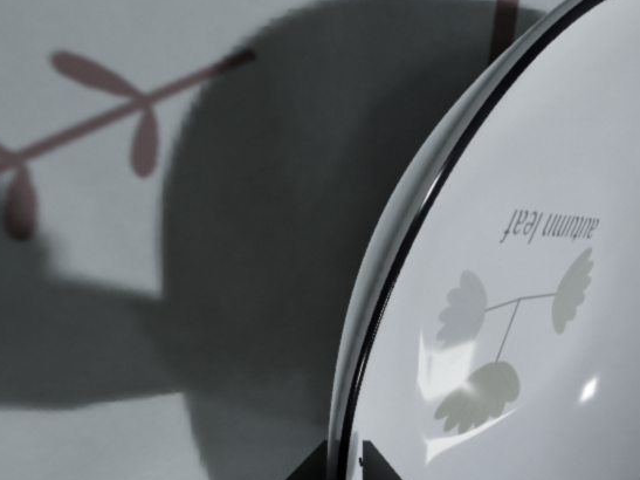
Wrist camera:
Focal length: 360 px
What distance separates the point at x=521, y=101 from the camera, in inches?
2.9 in
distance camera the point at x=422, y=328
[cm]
10.1 cm
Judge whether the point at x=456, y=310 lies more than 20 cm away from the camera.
no
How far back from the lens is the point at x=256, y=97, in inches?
3.2 in
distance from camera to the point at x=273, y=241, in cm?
9.4 cm
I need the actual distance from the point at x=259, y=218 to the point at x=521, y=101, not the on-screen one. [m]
0.066 m
